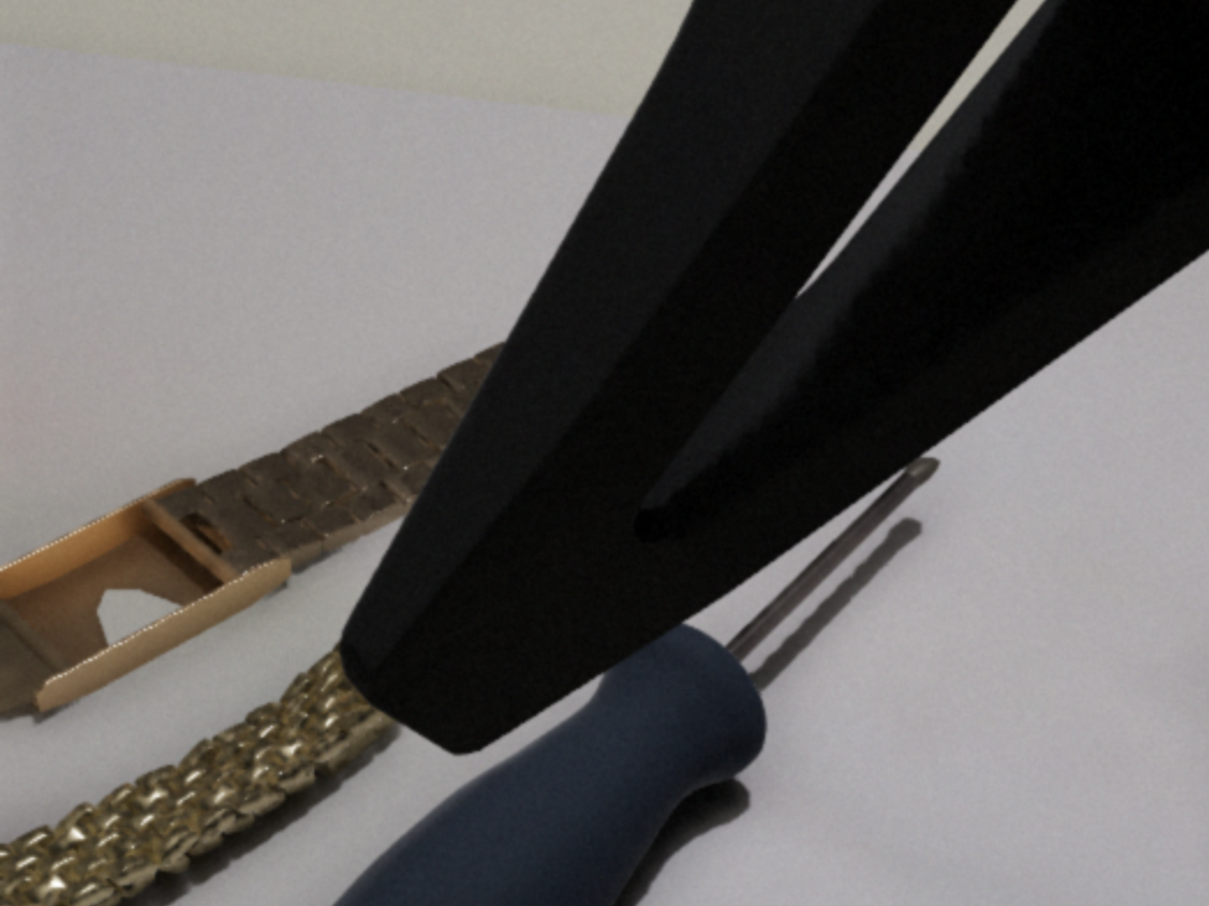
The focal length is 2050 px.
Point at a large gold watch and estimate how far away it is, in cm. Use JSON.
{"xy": [352, 486], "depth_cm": 32.8}
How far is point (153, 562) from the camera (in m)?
0.317
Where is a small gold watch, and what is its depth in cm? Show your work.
Position in the image: (324, 740)
Edges: (157, 767), (207, 850)
Size in pixels = √((207 − 157)² + (850 − 767)²) = 97 px
Actual size ≈ 1.4 cm
Depth = focal length × actual size ÷ size in pixels = 2050 × 1.4 ÷ 97 = 29.6 cm
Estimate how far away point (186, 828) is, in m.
0.267
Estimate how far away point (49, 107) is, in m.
0.412
